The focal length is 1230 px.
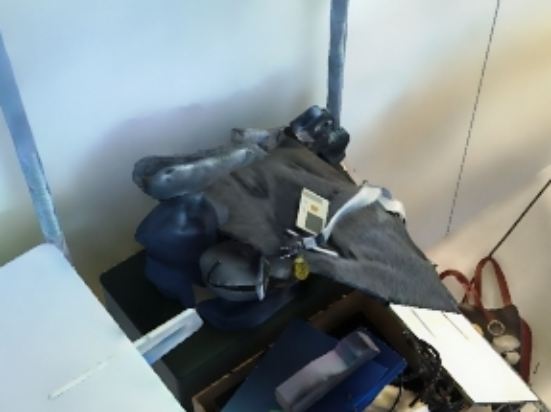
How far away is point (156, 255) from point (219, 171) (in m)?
0.151

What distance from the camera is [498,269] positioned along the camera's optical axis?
9.463 ft

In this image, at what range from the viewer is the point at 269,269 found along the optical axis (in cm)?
174.2

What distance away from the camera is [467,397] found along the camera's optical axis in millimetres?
1721

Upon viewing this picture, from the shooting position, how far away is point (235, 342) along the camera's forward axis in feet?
5.980

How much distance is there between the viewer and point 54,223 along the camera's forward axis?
1731 millimetres

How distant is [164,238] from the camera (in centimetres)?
173.5

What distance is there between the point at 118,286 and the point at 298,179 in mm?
310

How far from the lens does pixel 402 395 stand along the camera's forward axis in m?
1.759

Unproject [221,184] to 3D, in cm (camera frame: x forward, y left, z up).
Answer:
(179.7, 7.6, 3.0)

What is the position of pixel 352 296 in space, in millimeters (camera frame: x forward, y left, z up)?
(1870, -116, -137)

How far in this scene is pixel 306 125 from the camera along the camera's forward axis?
6.209 ft
